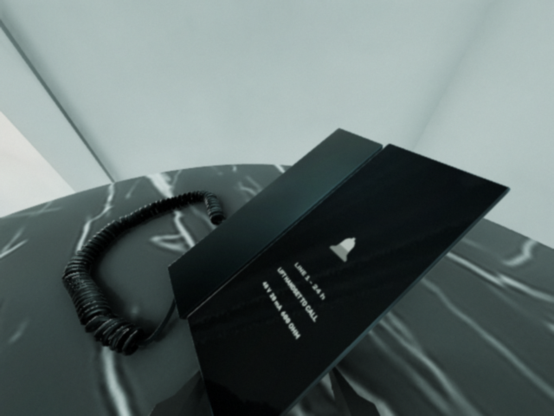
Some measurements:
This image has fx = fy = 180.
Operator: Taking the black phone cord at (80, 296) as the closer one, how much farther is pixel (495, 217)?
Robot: Pixel (495, 217) is farther by 0.285 m.
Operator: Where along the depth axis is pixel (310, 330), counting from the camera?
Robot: The depth is 0.093 m.
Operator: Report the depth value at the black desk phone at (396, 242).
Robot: Roughly 0.101 m.
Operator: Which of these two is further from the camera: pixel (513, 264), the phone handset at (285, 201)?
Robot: It's pixel (513, 264).
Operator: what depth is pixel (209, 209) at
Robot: It's 0.214 m away.
